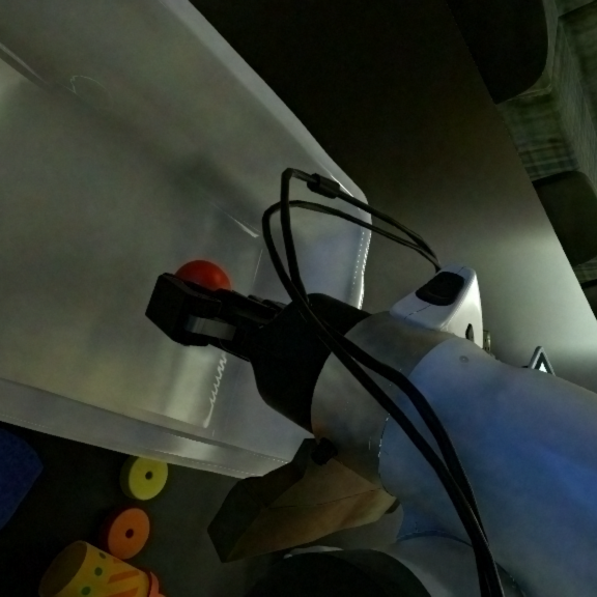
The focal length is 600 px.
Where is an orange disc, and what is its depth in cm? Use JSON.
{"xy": [120, 526], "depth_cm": 41.8}
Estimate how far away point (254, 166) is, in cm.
48.5
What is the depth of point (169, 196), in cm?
48.0
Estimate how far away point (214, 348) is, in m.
0.512
